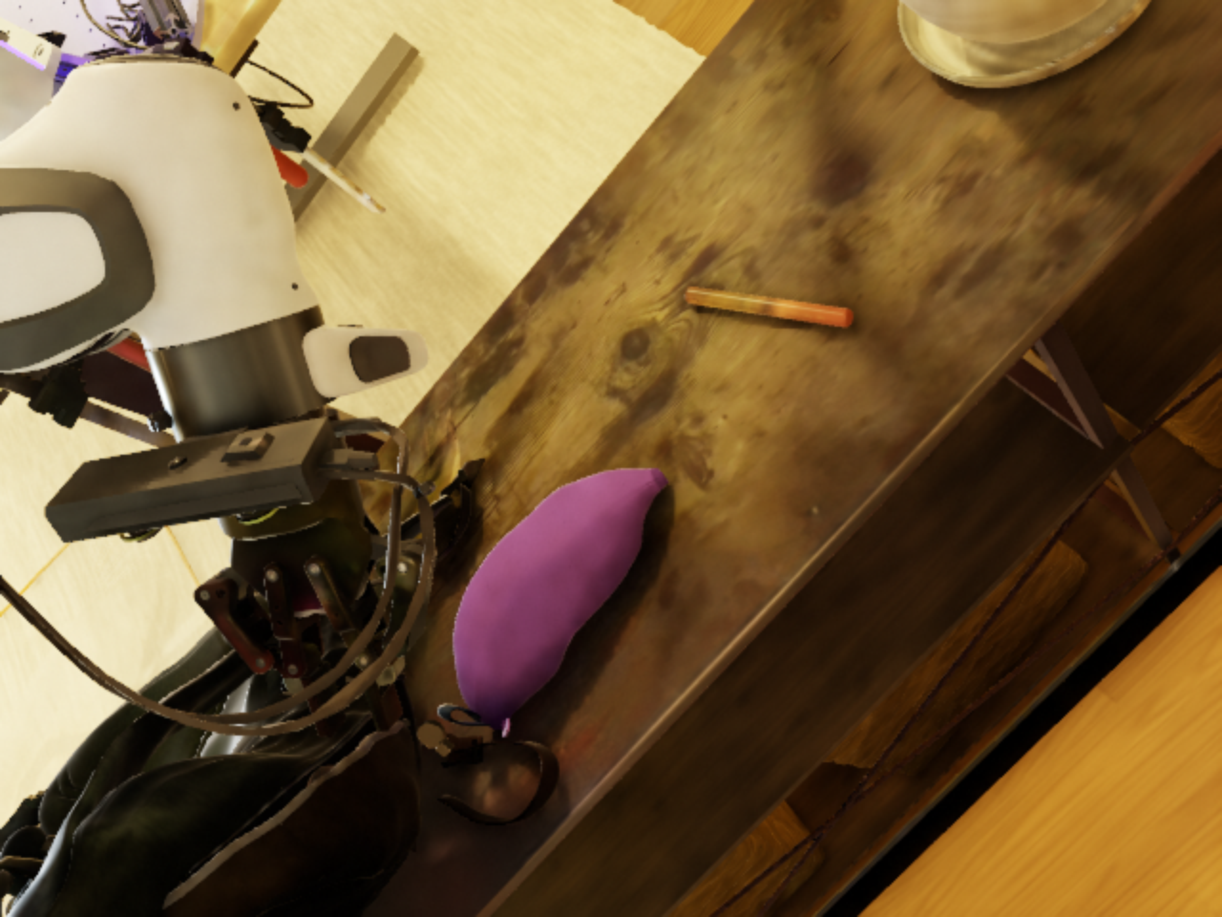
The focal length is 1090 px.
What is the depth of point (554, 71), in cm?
204.2
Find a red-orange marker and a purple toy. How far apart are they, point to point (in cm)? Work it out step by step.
Red-orange marker: pixel (766, 308), depth ≈ 73.4 cm
Purple toy: pixel (527, 635), depth ≈ 72.6 cm
Difference in the image plane ≈ 27.0 cm
Depth difference = 73.4 - 72.6 = 0.8 cm
Total distance = sqrt(difference in the image plane^2 + depth difference^2) = sqrt(27.0^2 + 0.8^2) = 27.0 cm
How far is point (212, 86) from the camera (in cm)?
50.4
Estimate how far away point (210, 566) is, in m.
2.156
